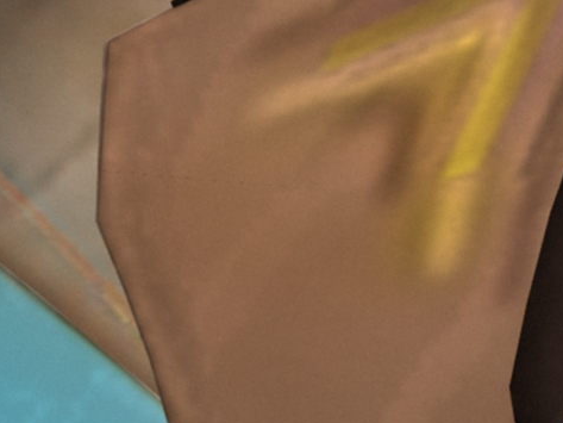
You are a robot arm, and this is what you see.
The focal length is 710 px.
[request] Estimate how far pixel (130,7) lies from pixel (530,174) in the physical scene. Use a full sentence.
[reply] The vector from pixel (530,174) to pixel (130,7) has a length of 0.226 m.
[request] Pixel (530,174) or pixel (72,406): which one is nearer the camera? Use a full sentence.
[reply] Between pixel (530,174) and pixel (72,406), the one closer to the camera is pixel (530,174).
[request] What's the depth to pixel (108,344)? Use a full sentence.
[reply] Looking through the camera, pixel (108,344) is about 0.297 m away.
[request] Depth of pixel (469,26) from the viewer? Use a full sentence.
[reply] Pixel (469,26) lies at roughly 0.068 m from the camera.
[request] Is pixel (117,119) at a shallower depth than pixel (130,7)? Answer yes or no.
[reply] Yes
